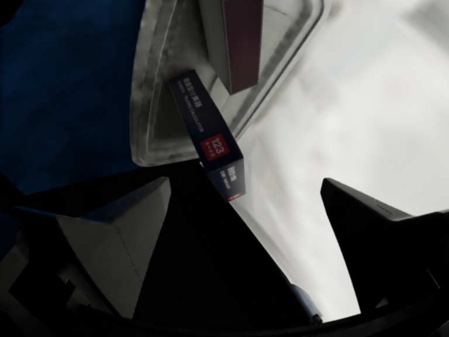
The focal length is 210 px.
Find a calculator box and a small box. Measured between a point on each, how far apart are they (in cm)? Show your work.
Calculator box: pixel (221, 140), depth ≈ 20.1 cm
Small box: pixel (230, 35), depth ≈ 14.8 cm
Gap in the image plane ≈ 8.3 cm
Depth gap = 20.1 − 14.8 = 5.3 cm
Total distance = √(gap in the image plane² + depth gap²) = √(8.3² + 5.3²) = 9.8 cm
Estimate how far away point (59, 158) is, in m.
0.260
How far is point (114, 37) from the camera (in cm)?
15.7
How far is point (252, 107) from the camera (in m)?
0.360
